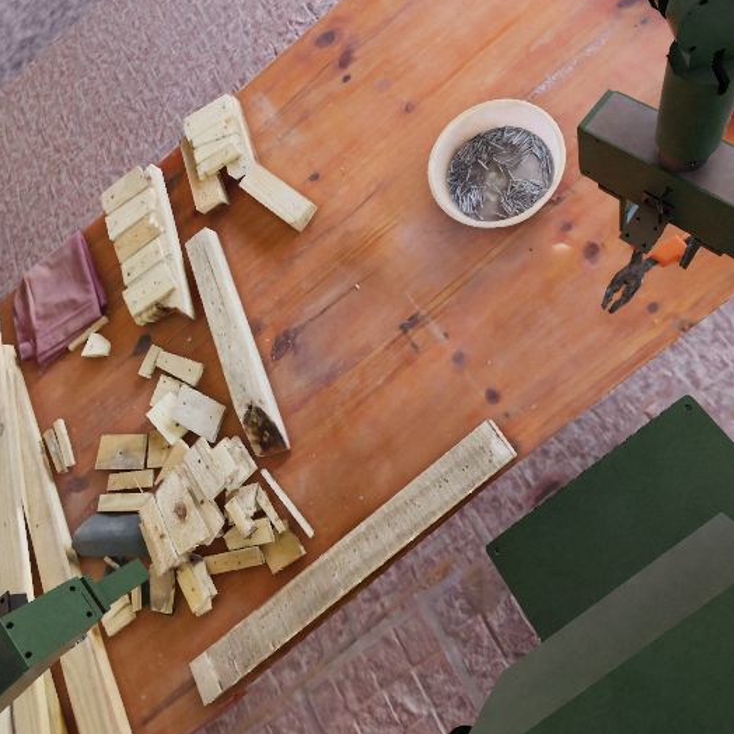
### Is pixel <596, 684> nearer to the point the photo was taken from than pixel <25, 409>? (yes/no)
Yes.

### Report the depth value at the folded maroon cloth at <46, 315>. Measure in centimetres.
96.9 centimetres.

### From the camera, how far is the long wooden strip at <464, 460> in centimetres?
61.6 centimetres.

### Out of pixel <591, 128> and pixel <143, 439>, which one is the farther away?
Pixel <143, 439>.

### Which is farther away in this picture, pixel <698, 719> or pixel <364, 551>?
Pixel <364, 551>.

